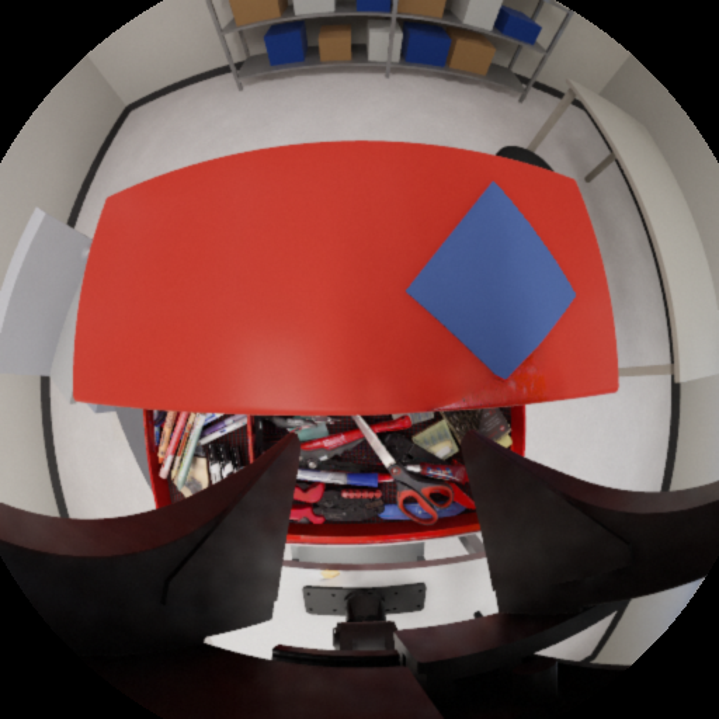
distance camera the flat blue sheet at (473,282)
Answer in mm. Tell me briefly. About 211 mm from the camera.
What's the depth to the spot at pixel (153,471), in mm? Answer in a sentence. It's 281 mm away.
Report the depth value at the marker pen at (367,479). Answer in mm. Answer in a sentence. I'd say 324 mm.
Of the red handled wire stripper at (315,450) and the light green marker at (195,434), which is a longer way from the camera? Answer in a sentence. My answer is the red handled wire stripper.
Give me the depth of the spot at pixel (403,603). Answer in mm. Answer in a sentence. It's 338 mm away.
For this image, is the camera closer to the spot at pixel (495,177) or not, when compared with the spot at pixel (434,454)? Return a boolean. True
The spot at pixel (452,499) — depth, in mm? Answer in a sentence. It's about 327 mm away.
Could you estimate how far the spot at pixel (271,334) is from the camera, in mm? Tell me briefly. 208 mm.
